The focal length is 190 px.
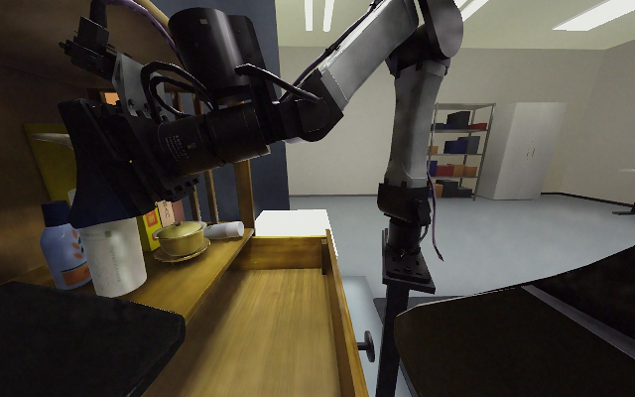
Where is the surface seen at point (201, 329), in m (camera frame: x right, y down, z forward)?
(-0.229, 0.258, 0.369)

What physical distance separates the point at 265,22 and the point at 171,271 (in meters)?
1.821

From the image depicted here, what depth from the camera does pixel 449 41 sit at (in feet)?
0.886

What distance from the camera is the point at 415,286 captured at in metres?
0.306

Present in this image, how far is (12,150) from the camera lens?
330mm

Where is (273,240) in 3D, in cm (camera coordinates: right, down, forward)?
(-12.6, 12.0, 53.0)

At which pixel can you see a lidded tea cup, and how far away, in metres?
(190,242), 0.361 metres

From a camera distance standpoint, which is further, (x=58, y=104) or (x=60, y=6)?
(x=60, y=6)

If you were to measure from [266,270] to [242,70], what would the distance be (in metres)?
0.511

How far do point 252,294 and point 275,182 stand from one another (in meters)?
1.317

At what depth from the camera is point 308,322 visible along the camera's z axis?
1.255 ft

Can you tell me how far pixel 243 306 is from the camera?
423mm

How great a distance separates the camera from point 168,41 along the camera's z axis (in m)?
0.213

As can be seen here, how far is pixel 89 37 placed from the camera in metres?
0.152

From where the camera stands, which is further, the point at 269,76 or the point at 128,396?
the point at 269,76

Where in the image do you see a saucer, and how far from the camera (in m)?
(161, 257), 0.361 m

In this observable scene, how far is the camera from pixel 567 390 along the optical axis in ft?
0.076

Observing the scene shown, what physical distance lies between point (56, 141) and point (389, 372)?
2.332 feet
